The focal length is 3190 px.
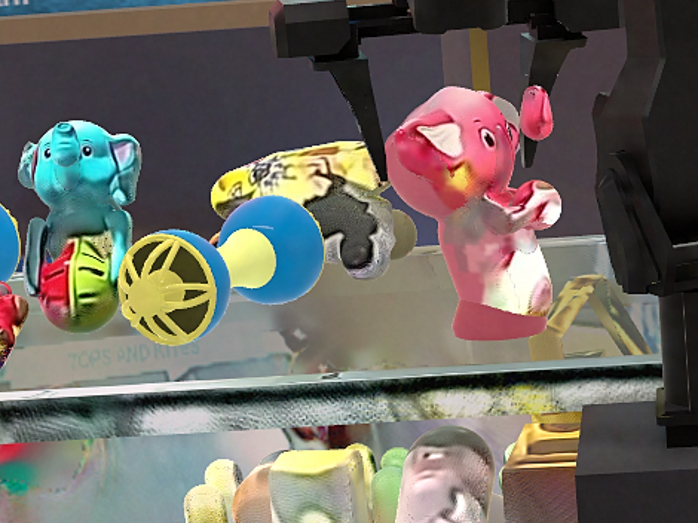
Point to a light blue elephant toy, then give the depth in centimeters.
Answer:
(76, 152), 178.4 centimeters

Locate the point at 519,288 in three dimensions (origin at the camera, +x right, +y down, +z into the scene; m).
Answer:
(0.091, 0.015, 1.701)

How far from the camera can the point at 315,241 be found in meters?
1.832

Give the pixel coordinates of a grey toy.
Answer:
(461, 505)

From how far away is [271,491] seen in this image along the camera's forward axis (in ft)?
5.939

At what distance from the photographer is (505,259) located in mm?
1698

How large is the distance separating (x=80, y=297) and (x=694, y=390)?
46.9 cm

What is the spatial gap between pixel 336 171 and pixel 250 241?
0.401 feet

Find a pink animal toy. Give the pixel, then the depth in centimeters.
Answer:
[440,176], 168.4 centimeters

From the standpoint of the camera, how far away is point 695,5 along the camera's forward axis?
4.744 ft

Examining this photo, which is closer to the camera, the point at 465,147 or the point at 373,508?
the point at 465,147

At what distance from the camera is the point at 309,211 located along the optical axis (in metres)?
1.914

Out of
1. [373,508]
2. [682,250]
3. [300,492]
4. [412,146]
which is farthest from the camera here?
[373,508]

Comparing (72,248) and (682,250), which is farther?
(72,248)

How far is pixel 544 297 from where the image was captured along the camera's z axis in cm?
171.1

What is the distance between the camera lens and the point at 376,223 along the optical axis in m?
1.911

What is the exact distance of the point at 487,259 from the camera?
169.7 cm

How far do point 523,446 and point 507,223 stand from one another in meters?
0.212

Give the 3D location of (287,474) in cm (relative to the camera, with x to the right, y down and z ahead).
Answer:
(-3.5, 12.0, 180.5)

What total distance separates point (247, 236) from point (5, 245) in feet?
0.647
